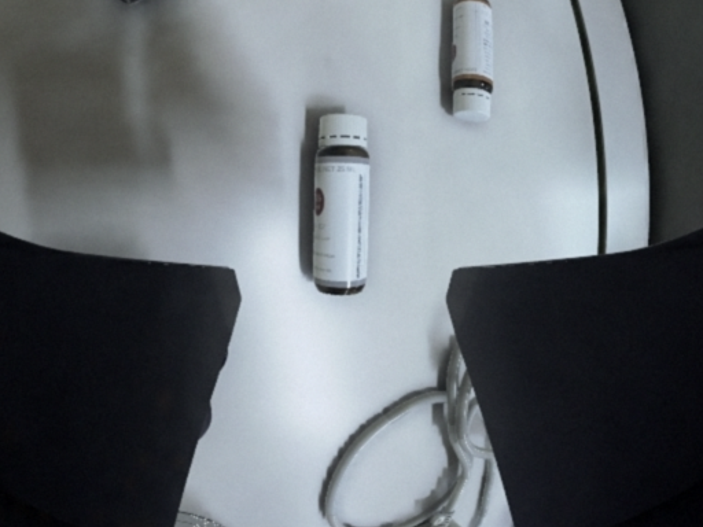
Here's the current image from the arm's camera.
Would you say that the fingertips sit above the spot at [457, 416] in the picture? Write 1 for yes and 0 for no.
1
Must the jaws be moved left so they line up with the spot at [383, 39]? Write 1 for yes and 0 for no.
0
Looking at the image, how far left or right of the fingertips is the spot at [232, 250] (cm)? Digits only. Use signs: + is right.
-4.9
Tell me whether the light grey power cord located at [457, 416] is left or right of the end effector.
right
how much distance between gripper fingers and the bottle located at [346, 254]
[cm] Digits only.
5.6
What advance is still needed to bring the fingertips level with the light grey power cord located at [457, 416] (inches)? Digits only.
1.0
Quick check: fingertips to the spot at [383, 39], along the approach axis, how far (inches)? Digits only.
5.2
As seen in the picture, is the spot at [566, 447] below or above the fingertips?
below
